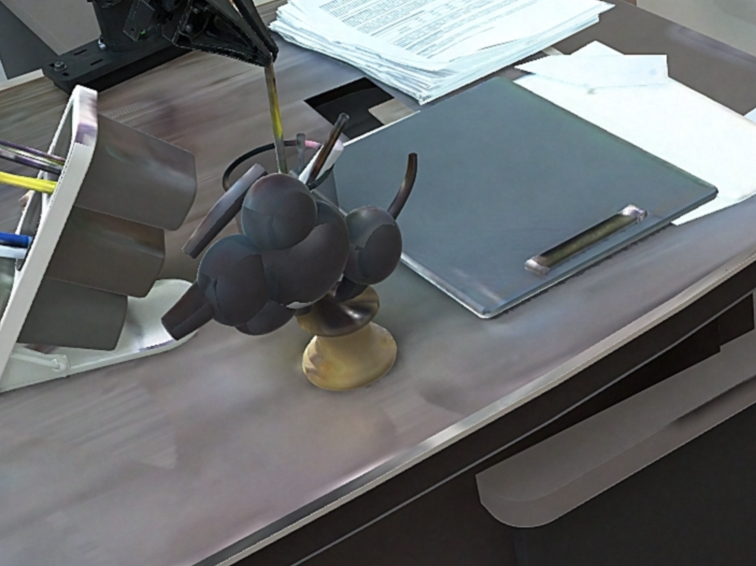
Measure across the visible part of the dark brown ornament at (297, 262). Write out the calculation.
True span ≈ 15.3 cm
Edge pixels: (182, 250), (391, 273)
Span in the image = √((391 - 182)² + (273 - 250)²) = 210 px
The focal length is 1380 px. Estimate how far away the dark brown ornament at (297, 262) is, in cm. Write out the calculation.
Distance from the camera = focal length · true span / span in the image = 1380 · 15.3 / 210 = 100.5 cm
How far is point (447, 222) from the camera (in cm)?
115.3
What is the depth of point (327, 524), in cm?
92.7
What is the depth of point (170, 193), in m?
1.016
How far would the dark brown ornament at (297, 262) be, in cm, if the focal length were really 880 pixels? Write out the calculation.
Distance from the camera = focal length · true span / span in the image = 880 · 15.3 / 210 = 64.1 cm
